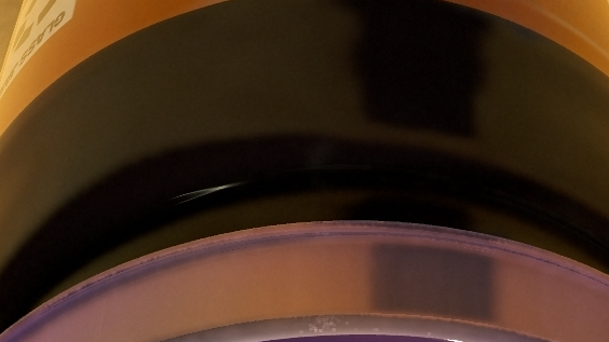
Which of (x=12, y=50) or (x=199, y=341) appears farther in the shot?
(x=12, y=50)

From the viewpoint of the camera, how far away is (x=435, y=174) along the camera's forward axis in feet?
0.302

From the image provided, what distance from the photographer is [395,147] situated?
92mm

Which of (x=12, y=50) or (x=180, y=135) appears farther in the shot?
(x=12, y=50)

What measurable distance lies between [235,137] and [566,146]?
25 mm

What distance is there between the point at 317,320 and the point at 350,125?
21 mm

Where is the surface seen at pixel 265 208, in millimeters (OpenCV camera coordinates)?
(-3, 3, 91)

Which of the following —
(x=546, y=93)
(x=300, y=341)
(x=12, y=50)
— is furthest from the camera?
(x=12, y=50)

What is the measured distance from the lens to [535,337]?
7.8 cm

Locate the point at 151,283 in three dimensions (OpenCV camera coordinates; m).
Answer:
(-0.010, 0.007, 0.083)

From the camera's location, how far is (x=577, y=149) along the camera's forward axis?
0.324ft

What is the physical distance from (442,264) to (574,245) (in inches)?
0.69

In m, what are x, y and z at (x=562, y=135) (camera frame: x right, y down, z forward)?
(0.019, -0.003, 0.099)

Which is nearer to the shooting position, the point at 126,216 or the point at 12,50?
the point at 126,216

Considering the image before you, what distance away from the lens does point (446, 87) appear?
0.097 meters

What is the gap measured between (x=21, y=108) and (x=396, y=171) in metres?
0.036

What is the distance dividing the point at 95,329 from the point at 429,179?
0.026 meters

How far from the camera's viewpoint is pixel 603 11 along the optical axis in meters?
0.123

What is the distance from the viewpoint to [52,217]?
0.097 metres

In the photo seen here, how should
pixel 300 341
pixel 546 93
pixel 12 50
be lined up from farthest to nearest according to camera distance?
1. pixel 12 50
2. pixel 546 93
3. pixel 300 341

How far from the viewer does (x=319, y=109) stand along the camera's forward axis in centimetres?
9.4

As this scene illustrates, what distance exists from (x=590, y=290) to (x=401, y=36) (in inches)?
1.05

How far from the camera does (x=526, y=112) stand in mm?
98
